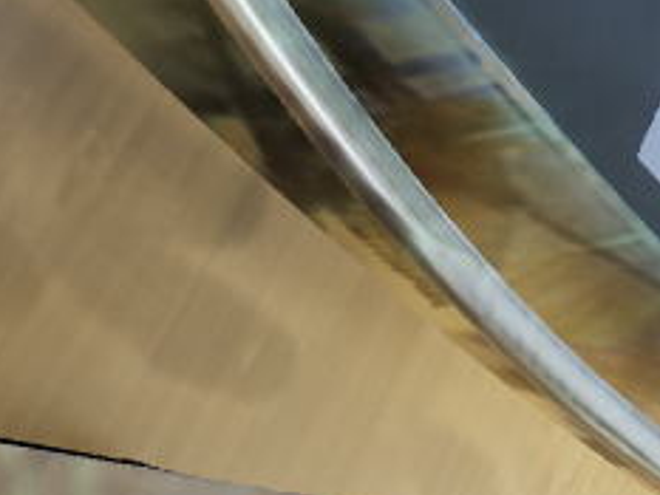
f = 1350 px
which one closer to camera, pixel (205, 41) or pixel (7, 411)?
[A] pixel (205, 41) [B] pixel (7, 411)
A
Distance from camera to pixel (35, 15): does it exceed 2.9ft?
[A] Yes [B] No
A
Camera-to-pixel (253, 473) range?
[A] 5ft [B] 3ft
A
